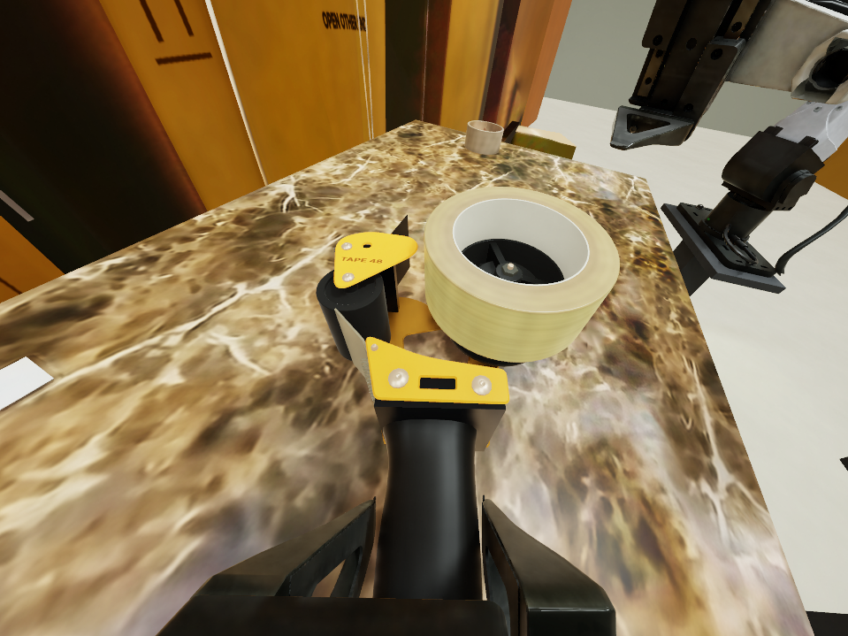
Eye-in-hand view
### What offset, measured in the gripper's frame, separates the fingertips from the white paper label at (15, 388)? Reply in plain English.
Estimate: 282mm left, 40mm up and 57mm forward.

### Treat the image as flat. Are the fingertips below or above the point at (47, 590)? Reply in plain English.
The fingertips appear above the point at (47, 590) in the image.

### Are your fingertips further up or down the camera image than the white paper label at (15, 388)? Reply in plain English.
The fingertips are further down in the camera image.

